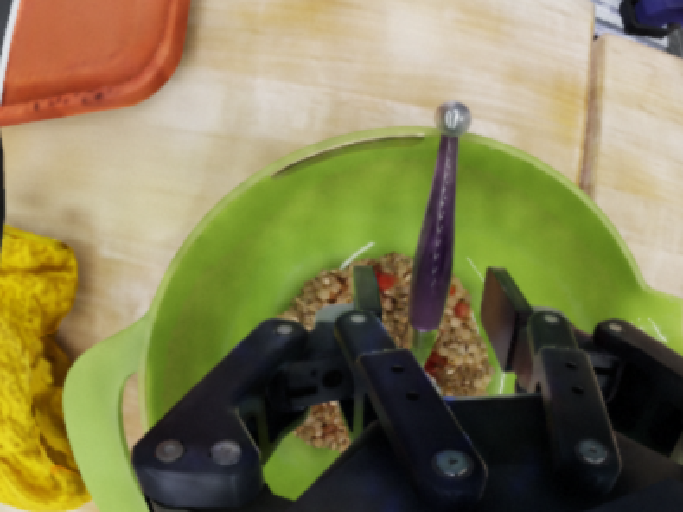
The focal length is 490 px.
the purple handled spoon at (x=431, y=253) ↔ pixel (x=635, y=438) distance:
8.8 cm
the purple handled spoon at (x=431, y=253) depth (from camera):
16.3 cm
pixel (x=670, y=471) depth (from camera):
7.2 cm
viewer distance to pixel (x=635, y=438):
10.7 cm
